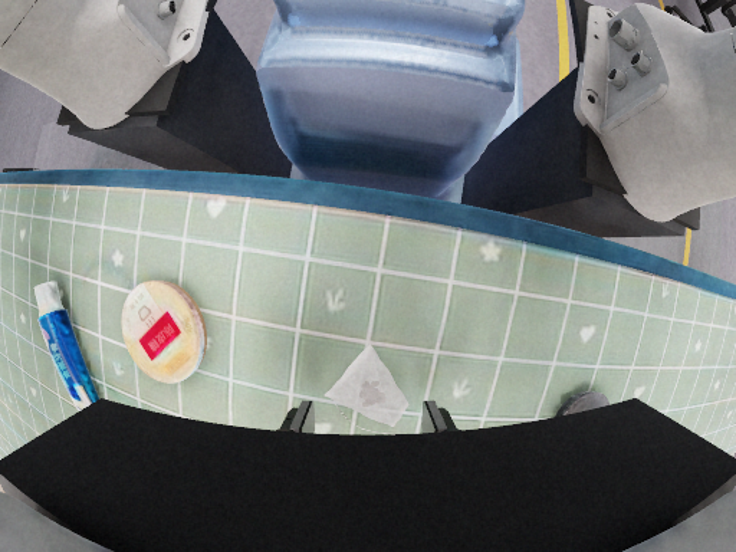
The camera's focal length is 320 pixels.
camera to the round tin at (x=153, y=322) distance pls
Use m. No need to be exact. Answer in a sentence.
In camera coordinates, the round tin at (x=153, y=322) has a depth of 0.20 metres.

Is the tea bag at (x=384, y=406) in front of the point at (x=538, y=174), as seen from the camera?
yes

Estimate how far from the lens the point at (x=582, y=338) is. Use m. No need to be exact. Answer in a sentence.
The distance from the camera to the point at (x=582, y=338) is 0.21 metres.

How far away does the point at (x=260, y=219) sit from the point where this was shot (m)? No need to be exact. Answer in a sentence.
The camera's distance to the point at (x=260, y=219) comes out to 0.21 metres.

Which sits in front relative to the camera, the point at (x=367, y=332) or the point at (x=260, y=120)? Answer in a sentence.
The point at (x=367, y=332) and the point at (x=260, y=120) differ in depth, and the closer of them is the point at (x=367, y=332).

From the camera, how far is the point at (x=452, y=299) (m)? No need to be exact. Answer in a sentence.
In camera coordinates, the point at (x=452, y=299) has a depth of 0.21 metres.

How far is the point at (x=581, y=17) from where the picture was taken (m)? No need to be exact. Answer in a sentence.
The distance from the camera to the point at (x=581, y=17) is 0.18 metres.

